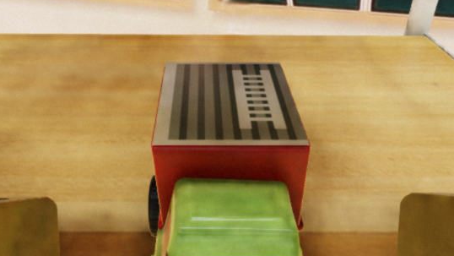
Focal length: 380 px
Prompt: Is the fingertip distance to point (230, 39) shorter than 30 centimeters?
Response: yes

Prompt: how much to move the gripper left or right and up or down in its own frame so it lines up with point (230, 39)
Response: right 0.7 centimeters, up 3.3 centimeters

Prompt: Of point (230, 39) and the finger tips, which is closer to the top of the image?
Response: point (230, 39)

